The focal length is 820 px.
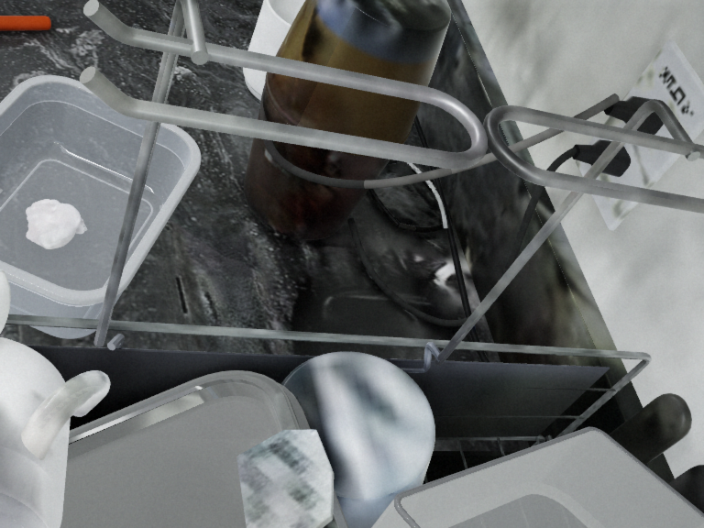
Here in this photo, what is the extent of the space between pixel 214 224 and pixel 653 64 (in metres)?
0.341

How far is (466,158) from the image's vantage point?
0.217m

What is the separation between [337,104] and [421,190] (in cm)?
22.9

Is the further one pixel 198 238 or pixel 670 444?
pixel 198 238

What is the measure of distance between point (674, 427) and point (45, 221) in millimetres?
425

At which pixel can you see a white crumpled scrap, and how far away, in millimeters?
[61, 223], 564 millimeters

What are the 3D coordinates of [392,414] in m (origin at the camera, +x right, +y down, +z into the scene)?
(0.019, 0.070, 0.378)

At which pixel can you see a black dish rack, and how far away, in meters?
[509, 411], 0.491 meters

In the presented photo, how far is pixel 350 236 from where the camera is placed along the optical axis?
69.4 centimetres

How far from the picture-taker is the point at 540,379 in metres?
0.466

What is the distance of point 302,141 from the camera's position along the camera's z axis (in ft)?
0.656

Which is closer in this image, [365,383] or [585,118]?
[365,383]

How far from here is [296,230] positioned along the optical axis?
0.653m

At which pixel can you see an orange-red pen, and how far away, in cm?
[23, 25], 70.0 cm

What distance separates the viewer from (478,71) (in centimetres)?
74.1

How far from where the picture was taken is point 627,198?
23.8 cm

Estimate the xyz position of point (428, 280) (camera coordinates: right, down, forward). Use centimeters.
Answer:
(6.5, 1.4, 69.4)

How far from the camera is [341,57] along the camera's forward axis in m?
0.537

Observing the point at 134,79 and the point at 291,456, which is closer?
the point at 291,456

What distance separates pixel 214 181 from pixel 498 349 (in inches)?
13.00
